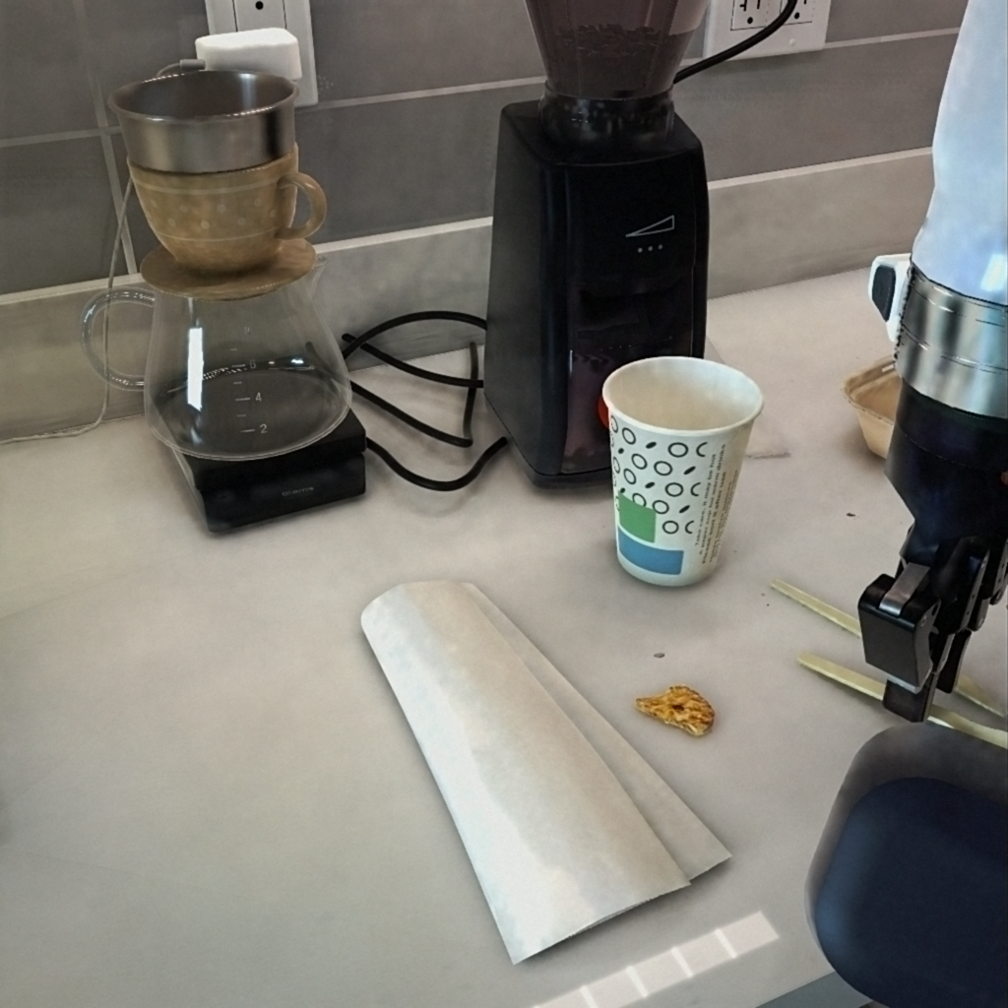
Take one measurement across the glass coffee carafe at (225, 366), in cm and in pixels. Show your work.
Physical size: about 15.1 cm
Endpoints: (111, 385), (339, 348)
Apparent size = sqrt((339 - 111)^2 + (385 - 348)^2) = 231 px
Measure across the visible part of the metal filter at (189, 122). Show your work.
Physical size: about 9.8 cm
Endpoints: (120, 127), (294, 116)
Apparent size = sqrt((294 - 120)^2 + (127 - 116)^2) = 174 px
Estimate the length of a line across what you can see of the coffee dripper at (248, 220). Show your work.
Physical size: about 10.6 cm
Endpoints: (151, 229), (325, 214)
Apparent size = sqrt((325 - 151)^2 + (229 - 214)^2) = 175 px
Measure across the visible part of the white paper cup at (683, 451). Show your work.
Physical size: about 13.5 cm
Endpoints: (683, 357), (683, 585)
Apparent size = 585 - 357 = 228 px
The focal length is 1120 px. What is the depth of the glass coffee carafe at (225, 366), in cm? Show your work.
Distance = focal length * physical size / apparent size = 1120 * 15.1 / 231 = 73.2 cm
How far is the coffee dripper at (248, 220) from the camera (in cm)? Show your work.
Distance = focal length * physical size / apparent size = 1120 * 10.6 / 175 = 67.8 cm
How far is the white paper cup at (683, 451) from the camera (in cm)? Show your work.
Distance = focal length * physical size / apparent size = 1120 * 13.5 / 228 = 66.3 cm
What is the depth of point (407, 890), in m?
0.493
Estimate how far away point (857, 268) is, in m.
1.070
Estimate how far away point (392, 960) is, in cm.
46.5
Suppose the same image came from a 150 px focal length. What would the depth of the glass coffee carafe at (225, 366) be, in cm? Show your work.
Distance = focal length * physical size / apparent size = 150 * 15.1 / 231 = 9.8 cm
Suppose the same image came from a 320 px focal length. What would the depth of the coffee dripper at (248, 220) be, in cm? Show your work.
Distance = focal length * physical size / apparent size = 320 * 10.6 / 175 = 19.4 cm
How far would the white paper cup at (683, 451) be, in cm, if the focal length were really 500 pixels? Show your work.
Distance = focal length * physical size / apparent size = 500 * 13.5 / 228 = 29.6 cm
